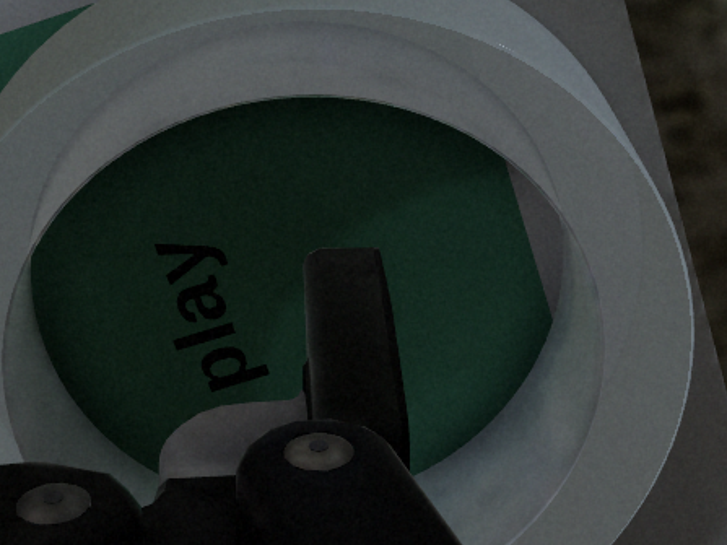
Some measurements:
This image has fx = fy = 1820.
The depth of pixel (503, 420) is 26.8 centimeters.
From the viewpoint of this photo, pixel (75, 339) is 26.1 centimeters away.
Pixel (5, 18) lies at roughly 23.9 centimeters from the camera.
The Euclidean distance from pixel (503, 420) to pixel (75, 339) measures 6.3 centimeters.
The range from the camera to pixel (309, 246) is 25.7 centimeters.
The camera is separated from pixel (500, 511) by 25.2 centimeters.
